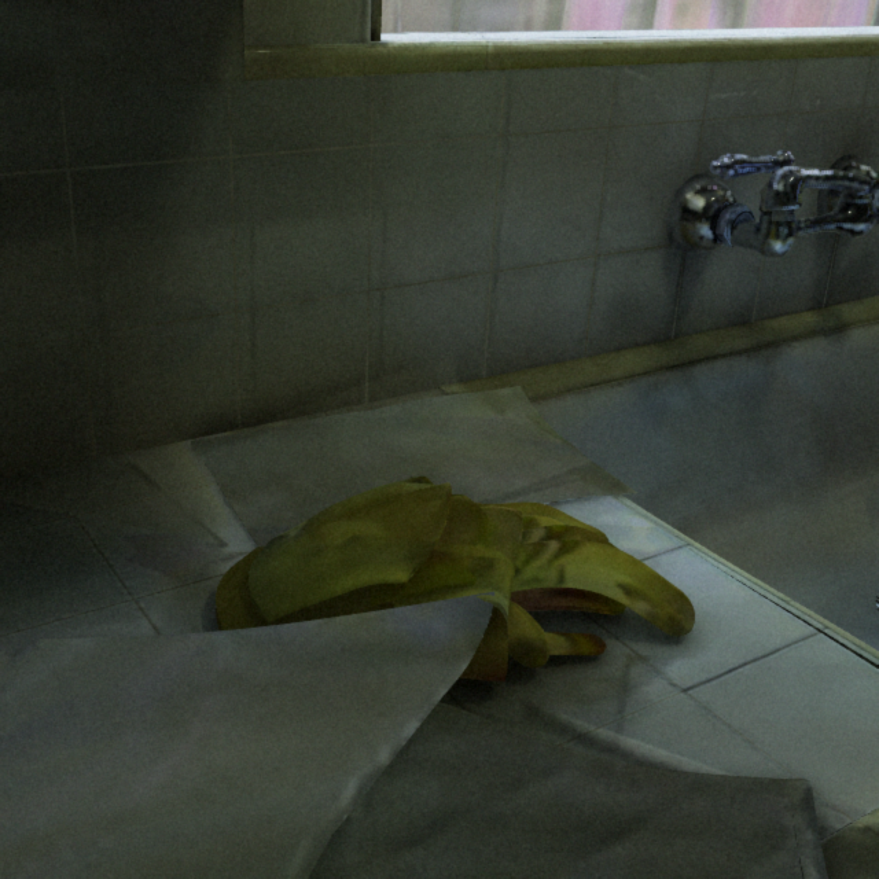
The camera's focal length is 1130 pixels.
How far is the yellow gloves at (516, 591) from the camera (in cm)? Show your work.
Actual span ≈ 24.3 cm
Edges: (268, 542), (693, 627)
Span in the image = √((693 − 268)² + (627 − 542)²) = 433 px
Depth = focal length × actual span ÷ span in the image = 1130 × 24.3 ÷ 433 = 63.4 cm
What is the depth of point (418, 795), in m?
0.503
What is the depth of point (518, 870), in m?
0.464
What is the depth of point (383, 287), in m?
0.877
